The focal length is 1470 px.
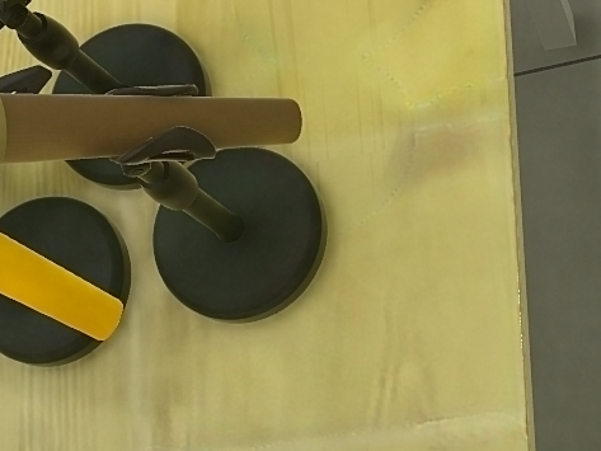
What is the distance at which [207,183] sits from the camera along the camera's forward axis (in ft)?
2.950

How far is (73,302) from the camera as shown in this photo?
77.6 cm

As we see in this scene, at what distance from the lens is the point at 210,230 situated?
2.917ft

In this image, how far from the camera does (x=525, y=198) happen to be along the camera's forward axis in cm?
162.9

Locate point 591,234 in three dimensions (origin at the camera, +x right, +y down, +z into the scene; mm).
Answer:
(314, 10, 1597)

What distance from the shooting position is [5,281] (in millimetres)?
762

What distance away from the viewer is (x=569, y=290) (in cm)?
158.9

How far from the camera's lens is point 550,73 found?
1657mm

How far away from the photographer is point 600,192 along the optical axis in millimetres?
1606

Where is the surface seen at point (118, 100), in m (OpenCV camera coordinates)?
(-0.088, -0.060, 0.705)

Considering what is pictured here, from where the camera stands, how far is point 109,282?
0.905m
